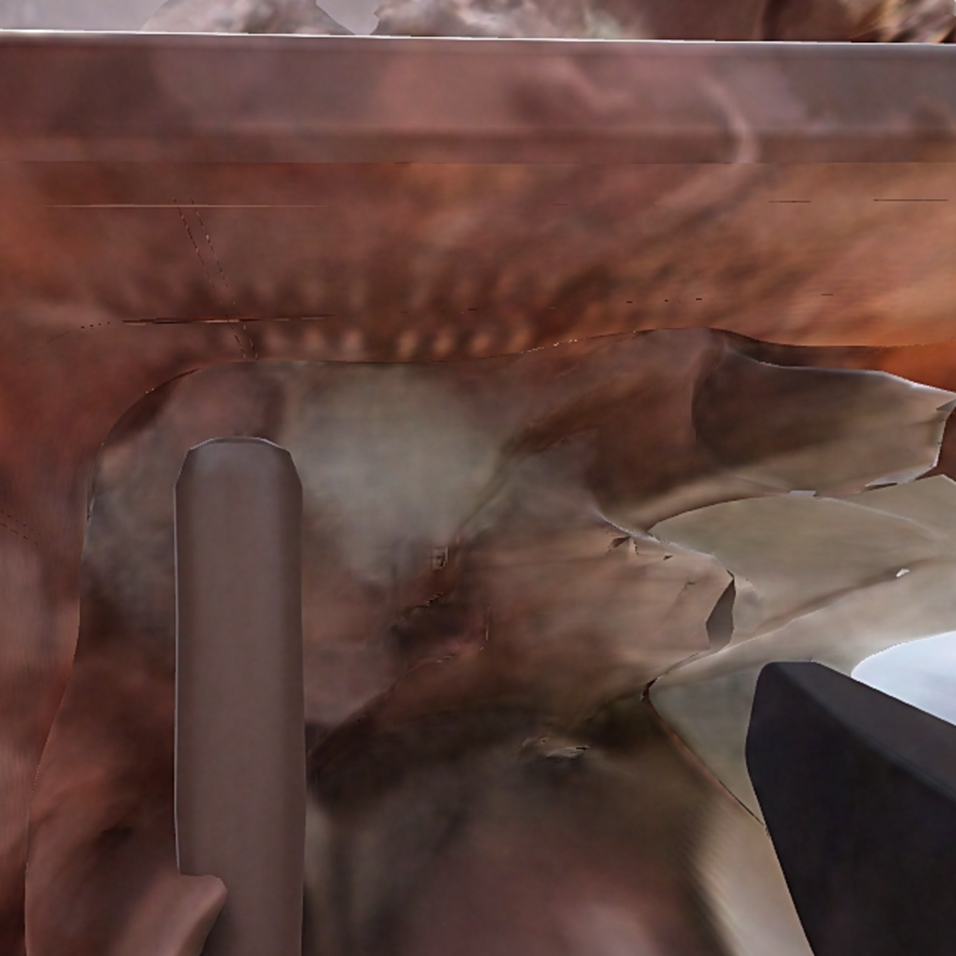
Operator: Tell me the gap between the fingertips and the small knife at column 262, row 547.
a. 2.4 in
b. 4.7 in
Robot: a
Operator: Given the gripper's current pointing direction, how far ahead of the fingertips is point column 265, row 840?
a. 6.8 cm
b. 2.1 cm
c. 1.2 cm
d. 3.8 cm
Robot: d
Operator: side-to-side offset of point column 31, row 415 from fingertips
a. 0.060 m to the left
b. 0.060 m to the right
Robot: a
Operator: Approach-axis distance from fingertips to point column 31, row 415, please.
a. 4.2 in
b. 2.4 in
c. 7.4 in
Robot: a
